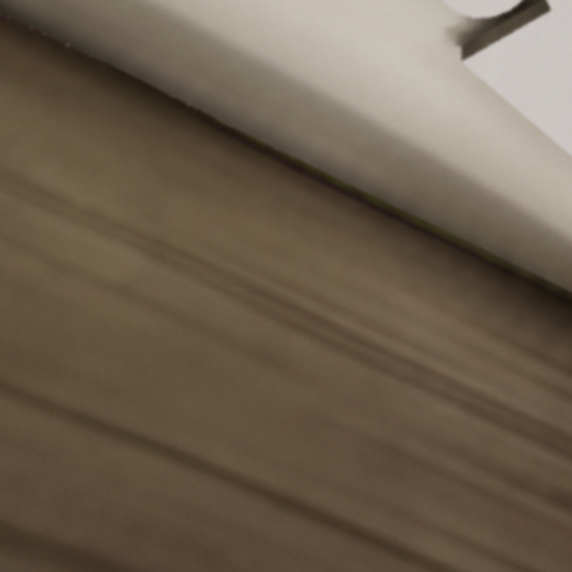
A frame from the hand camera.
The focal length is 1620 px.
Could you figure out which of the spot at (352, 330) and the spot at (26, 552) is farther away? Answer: the spot at (352, 330)
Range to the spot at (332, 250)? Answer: approx. 42.8 centimetres
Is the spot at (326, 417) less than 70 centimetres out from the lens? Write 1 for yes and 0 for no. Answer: 1
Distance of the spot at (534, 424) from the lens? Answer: approx. 42.8 centimetres
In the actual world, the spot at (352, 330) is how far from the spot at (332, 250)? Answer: approx. 2.7 centimetres
